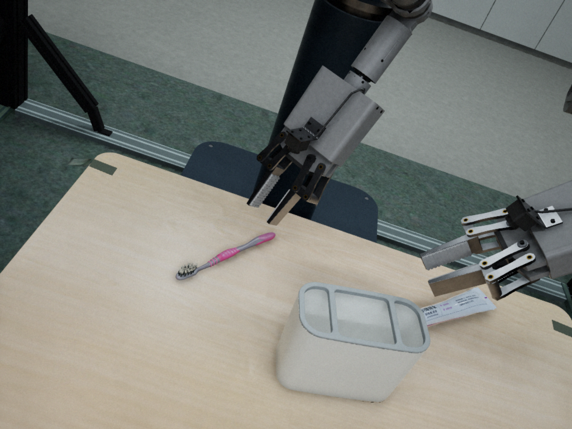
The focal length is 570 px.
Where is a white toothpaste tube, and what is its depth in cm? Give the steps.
Location: (460, 310)
Edge pixels: (455, 296), (460, 317)
Span in the image = sqrt((460 - 455)^2 + (317 - 296)^2) = 22 px
Physical span ≈ 3.3 cm
Distance = focal length * physical span / span in the image = 570 * 3.3 / 22 = 85.5 cm
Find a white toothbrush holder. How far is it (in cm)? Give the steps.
Location: (319, 333)
Edge pixels: (282, 332), (421, 355)
Span in the image = sqrt((421 - 282)^2 + (355 - 332)^2) = 141 px
Physical span ≈ 15.7 cm
Distance = focal length * physical span / span in the image = 570 * 15.7 / 141 = 63.5 cm
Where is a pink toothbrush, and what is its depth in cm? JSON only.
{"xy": [181, 276], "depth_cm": 74.5}
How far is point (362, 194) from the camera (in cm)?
161.0
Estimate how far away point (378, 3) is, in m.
1.001
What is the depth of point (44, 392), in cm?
58.7
